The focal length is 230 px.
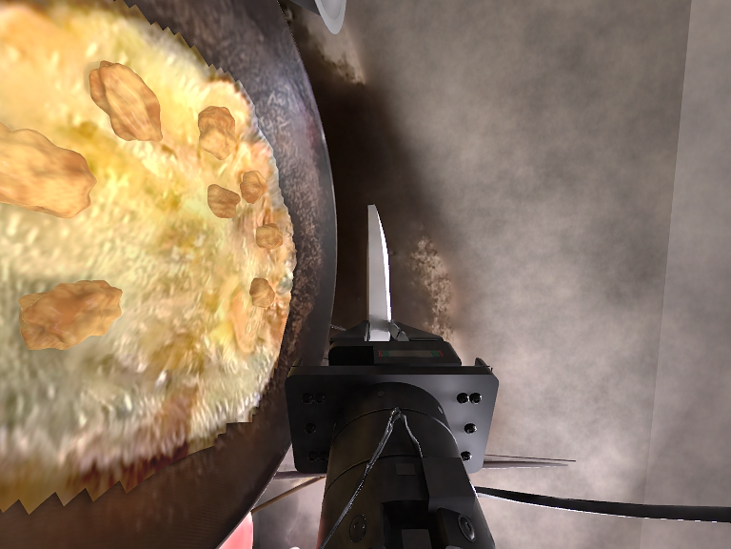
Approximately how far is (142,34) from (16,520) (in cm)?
38.1

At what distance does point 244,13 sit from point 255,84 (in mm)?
82

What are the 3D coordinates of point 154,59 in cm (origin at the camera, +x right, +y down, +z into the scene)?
(-22.3, -22.7, 23.8)

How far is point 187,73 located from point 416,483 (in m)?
0.438

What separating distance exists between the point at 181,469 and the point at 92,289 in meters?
0.201

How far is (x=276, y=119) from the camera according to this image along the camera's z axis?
42.8cm

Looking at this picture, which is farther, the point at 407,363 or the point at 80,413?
the point at 80,413

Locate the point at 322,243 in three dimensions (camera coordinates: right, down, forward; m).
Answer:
(-0.121, -0.087, 0.630)

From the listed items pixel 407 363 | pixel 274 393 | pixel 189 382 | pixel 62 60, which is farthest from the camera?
pixel 274 393

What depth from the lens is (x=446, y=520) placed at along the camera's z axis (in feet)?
0.198

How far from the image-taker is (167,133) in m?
0.263

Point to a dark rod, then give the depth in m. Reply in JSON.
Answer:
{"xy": [503, 465], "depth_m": 0.809}

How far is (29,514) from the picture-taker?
0.131 metres

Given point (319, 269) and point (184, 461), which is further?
point (319, 269)

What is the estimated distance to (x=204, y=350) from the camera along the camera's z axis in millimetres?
320

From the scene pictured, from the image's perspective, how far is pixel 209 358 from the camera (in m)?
0.331

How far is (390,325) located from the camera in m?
0.181

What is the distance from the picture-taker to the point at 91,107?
0.197 m
